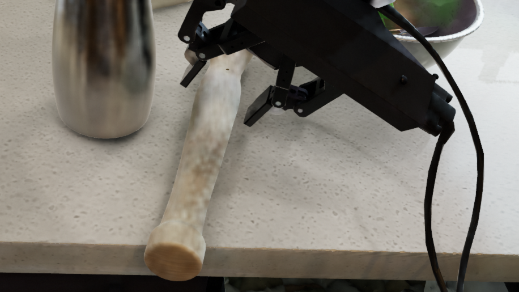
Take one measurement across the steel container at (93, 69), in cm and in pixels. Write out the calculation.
Physical span: about 8.3 cm
Edge pixels: (51, 69), (155, 69)
Apparent span = 155 - 51 = 104 px
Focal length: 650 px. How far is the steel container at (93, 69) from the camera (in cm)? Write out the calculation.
Depth = focal length * physical span / apparent span = 650 * 8.3 / 104 = 51.9 cm
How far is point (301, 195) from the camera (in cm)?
53.1
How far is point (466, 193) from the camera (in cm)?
56.0
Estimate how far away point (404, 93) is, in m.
0.403
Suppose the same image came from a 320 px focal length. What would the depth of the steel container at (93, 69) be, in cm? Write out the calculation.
Depth = focal length * physical span / apparent span = 320 * 8.3 / 104 = 25.5 cm
